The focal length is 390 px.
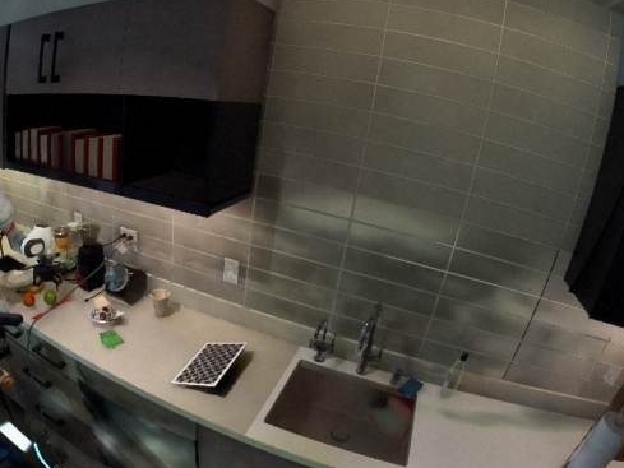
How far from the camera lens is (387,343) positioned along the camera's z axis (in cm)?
158.0

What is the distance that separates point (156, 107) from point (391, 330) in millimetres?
1320

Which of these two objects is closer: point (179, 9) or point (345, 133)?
point (179, 9)

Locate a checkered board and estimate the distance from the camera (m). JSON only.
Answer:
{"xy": [212, 355], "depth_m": 1.478}

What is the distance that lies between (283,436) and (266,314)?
63.1 cm

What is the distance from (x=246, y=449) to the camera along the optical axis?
1195mm

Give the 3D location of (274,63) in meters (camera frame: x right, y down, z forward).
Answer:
(-0.139, -0.655, 1.391)

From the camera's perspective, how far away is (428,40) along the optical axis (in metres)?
1.20

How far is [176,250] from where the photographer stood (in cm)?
177.1

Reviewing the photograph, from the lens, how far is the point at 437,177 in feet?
4.37

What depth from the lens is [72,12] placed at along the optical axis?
1.21m

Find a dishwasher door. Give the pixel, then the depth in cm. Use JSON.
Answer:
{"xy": [141, 446], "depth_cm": 138.8}

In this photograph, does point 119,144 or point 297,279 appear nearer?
point 119,144

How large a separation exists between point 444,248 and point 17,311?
76.38 inches

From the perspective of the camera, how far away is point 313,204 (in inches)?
59.25

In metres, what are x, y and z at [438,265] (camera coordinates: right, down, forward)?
(0.479, 0.117, 1.421)

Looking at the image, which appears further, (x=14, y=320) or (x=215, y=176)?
(x=215, y=176)

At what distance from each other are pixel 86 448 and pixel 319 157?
1921mm

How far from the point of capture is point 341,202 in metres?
1.47
